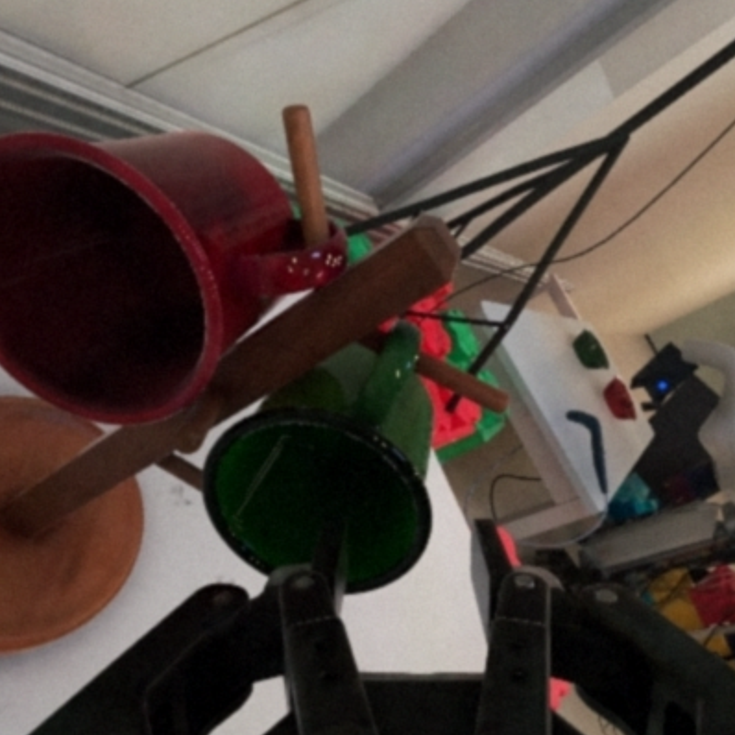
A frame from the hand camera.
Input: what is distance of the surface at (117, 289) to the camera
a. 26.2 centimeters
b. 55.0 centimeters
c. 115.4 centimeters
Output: a
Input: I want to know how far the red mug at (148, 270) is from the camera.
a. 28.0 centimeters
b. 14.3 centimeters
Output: a
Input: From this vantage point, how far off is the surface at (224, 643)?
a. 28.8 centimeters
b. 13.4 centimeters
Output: b
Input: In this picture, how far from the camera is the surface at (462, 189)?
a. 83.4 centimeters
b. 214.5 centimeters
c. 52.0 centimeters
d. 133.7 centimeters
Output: a
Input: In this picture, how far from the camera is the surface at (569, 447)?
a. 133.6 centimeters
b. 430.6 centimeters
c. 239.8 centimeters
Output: a
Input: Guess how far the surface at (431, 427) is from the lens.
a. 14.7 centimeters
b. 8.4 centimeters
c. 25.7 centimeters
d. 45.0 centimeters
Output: c
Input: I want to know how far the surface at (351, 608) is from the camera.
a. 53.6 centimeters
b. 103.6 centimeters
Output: a
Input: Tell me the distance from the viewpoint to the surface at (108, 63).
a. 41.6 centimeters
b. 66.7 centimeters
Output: b
